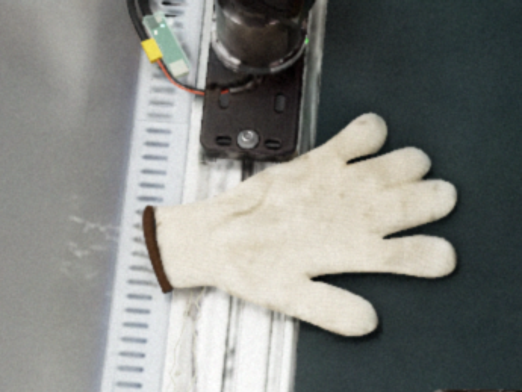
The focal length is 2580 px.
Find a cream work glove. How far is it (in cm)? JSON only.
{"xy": [315, 192], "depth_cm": 184.3}
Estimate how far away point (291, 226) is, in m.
1.832
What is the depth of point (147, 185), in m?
1.853
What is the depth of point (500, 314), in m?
1.825
